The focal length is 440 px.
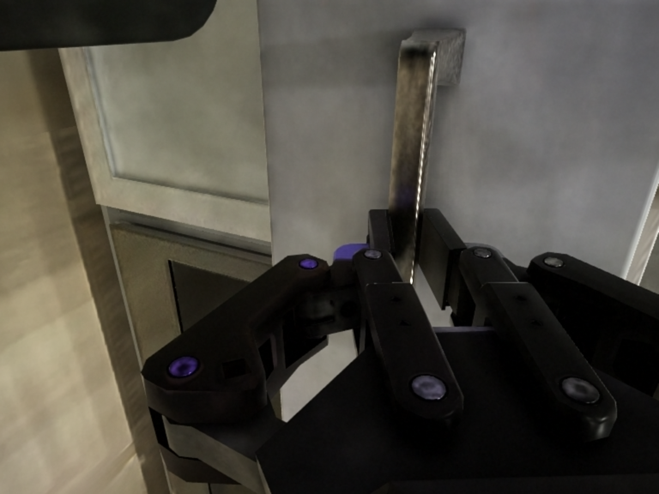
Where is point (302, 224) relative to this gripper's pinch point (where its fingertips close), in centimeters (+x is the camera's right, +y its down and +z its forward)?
(-4.2, -0.5, 4.6)

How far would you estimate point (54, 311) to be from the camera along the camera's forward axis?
90.1 centimetres

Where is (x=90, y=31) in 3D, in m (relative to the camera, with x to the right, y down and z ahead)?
(-0.045, -0.040, 0.083)

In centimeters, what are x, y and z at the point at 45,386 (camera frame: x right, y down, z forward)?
(-58.5, 28.7, 91.5)

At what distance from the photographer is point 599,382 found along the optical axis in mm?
78

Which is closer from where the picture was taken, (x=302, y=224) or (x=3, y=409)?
(x=302, y=224)

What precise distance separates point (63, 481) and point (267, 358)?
1.178 m

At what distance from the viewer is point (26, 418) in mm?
890

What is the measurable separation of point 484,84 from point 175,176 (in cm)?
61.9

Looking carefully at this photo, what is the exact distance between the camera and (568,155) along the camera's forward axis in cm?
15.8

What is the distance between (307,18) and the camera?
0.585 feet

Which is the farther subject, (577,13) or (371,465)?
(577,13)

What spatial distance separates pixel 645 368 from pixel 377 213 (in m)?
0.092

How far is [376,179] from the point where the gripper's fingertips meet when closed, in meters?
0.031

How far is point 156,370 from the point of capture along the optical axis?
0.086 metres

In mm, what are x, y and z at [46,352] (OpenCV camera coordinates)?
(-574, 213, 903)

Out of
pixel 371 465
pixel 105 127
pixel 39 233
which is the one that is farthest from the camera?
pixel 39 233

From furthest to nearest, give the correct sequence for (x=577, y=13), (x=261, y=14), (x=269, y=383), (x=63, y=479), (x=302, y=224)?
(x=63, y=479), (x=302, y=224), (x=261, y=14), (x=577, y=13), (x=269, y=383)

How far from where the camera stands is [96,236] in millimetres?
956

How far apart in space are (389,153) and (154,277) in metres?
0.708

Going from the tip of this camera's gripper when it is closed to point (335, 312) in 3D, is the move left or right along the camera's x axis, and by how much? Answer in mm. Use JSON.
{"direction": "left", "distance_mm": 27}

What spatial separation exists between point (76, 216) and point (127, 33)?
94.1 cm

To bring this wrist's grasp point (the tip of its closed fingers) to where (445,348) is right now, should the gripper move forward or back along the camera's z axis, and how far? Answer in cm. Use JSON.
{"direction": "back", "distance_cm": 7.7}

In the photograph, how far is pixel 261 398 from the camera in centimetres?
8.7

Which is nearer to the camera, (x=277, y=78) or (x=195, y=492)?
(x=277, y=78)

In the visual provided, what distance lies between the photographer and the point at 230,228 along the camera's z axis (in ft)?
2.244

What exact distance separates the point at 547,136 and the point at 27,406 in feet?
3.477
